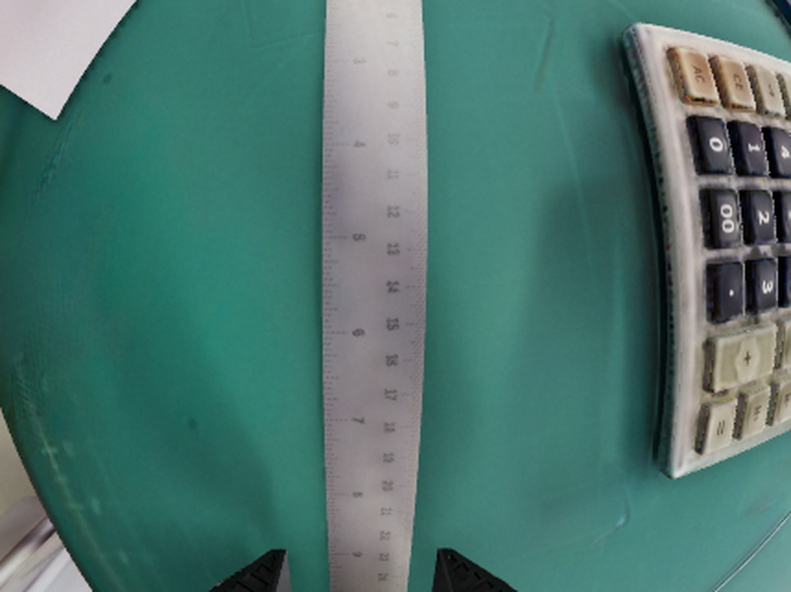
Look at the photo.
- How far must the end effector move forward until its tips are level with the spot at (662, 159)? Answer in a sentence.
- For the fingertips to be even with the spot at (662, 159), the arm must advance 0.3 inches.
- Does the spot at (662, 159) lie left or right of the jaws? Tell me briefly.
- The spot at (662, 159) is positioned to the gripper's right.
